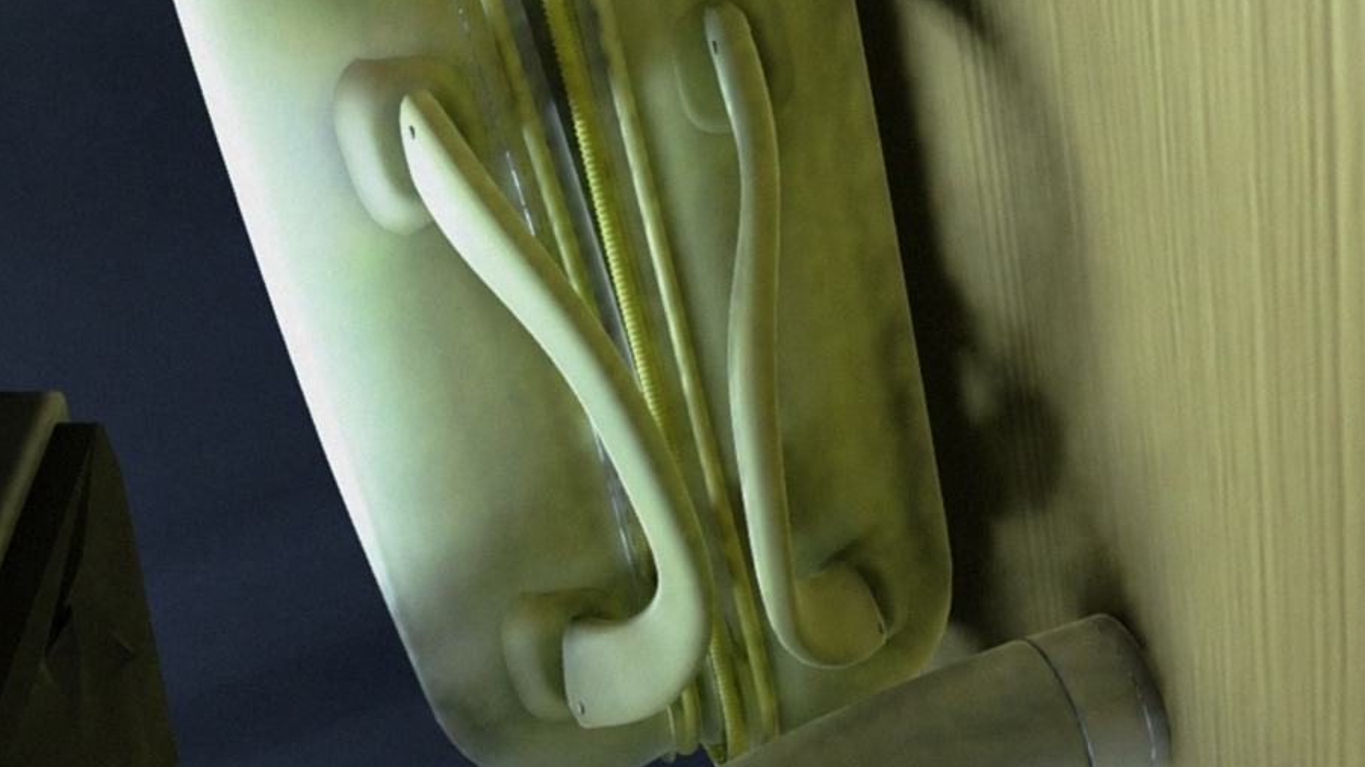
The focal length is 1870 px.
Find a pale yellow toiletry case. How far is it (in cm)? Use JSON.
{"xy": [686, 380], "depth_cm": 43.2}
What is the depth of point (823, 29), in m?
0.42
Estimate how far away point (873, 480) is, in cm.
46.0
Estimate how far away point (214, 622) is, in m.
1.40
